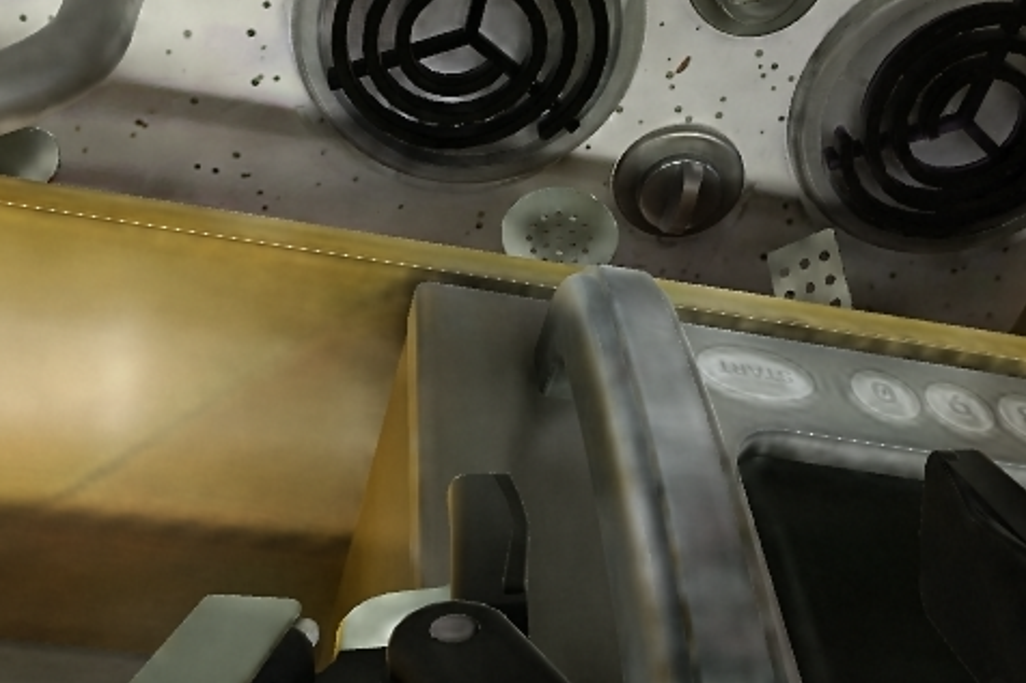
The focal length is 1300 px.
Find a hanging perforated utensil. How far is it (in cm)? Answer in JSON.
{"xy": [817, 270], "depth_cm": 47.6}
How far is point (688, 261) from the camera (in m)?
0.567
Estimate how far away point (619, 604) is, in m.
0.176
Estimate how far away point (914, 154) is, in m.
0.534
